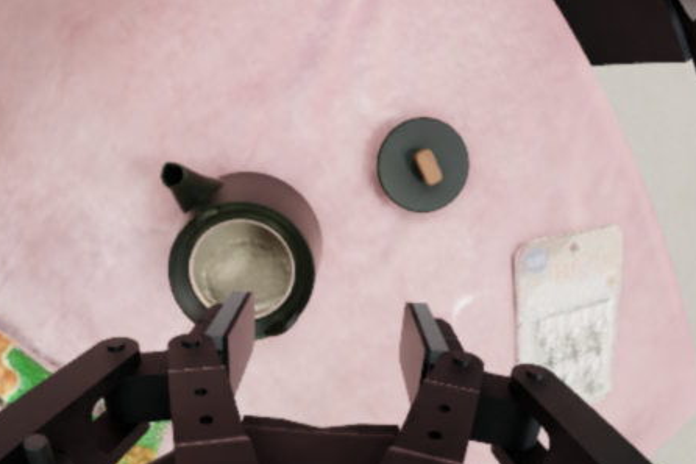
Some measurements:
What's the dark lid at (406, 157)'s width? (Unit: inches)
2.4 inches wide.
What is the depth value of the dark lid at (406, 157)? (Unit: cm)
Maybe 28.0 centimetres.
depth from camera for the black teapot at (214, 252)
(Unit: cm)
The black teapot at (214, 252) sits about 29.7 centimetres away.
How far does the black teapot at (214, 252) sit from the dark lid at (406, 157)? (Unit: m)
Just about 0.136 metres.
